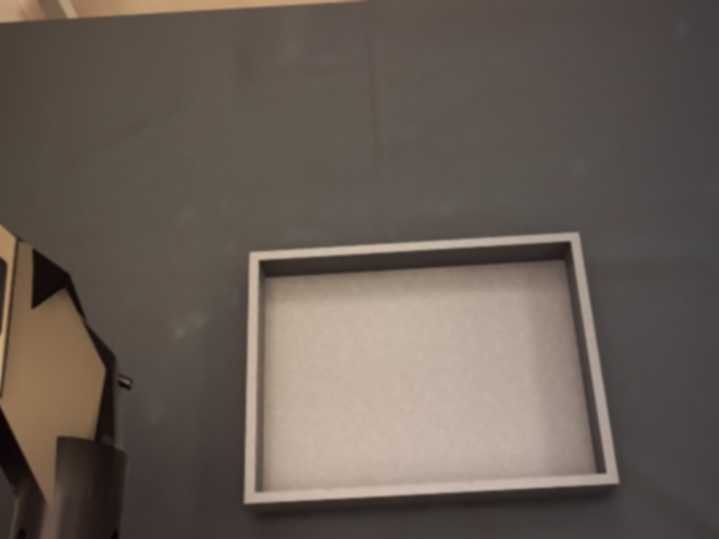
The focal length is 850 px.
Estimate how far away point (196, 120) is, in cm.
83.5
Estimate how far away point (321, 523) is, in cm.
66.9
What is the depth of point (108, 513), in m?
0.323
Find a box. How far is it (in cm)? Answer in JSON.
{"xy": [419, 392], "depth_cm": 70.5}
